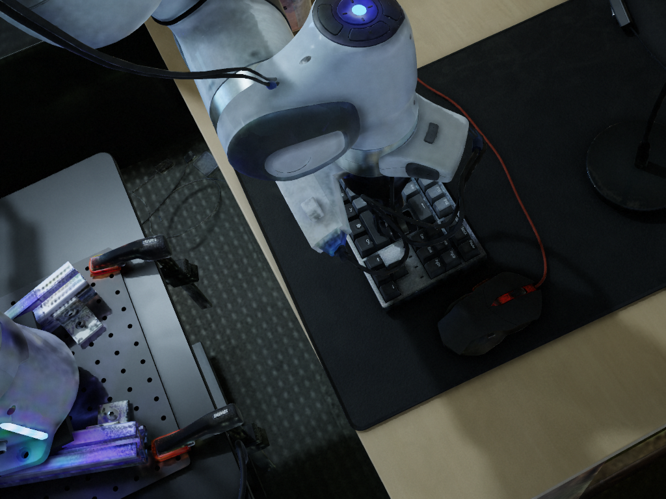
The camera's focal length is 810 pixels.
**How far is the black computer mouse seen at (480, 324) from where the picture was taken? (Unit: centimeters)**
86.0

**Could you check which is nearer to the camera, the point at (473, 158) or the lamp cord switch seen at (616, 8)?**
point at (473, 158)

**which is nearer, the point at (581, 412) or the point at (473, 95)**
point at (581, 412)

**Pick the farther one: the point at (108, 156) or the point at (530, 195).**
point at (108, 156)

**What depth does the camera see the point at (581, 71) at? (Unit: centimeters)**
102.5

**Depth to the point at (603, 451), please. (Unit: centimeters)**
82.7

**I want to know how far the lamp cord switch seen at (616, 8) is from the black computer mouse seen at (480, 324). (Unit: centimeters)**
47.0

